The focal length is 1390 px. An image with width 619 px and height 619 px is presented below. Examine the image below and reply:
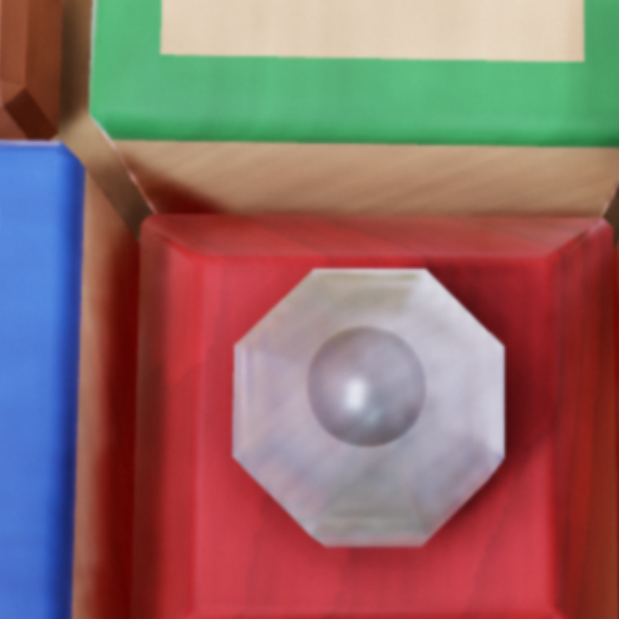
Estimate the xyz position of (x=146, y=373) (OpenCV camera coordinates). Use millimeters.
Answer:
(-10, 4, 89)

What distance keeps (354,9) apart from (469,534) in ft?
0.099

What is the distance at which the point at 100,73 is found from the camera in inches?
3.15

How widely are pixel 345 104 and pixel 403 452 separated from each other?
0.93 inches

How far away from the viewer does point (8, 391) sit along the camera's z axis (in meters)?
0.076

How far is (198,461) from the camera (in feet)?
0.263

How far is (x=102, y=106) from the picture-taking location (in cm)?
7.9

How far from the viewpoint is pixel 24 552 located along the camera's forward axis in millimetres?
74

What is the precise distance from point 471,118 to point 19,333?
0.089ft

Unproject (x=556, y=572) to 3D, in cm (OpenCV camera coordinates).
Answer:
(1.4, 1.5, 7.8)

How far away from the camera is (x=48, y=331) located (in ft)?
0.252

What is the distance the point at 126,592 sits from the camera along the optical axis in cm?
9.1

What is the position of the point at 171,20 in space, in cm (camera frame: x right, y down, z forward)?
(-0.7, -1.6, 8.0)

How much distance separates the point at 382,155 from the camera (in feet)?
0.271

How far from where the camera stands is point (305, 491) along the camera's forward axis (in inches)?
2.56
